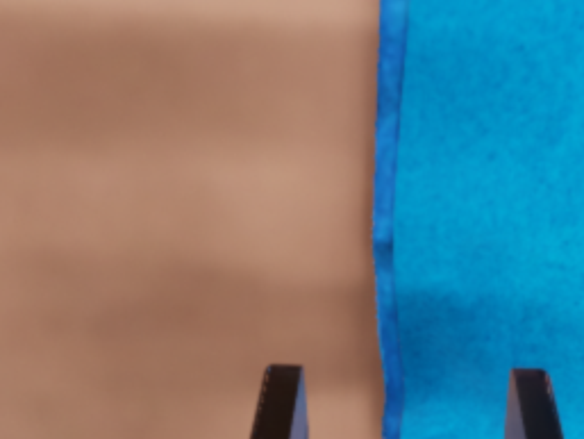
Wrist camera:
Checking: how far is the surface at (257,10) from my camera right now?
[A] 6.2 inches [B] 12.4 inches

A

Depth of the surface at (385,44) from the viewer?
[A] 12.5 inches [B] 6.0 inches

B

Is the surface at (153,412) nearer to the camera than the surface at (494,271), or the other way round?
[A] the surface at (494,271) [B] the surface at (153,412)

A

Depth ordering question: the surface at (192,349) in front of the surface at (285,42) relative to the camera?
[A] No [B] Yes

A

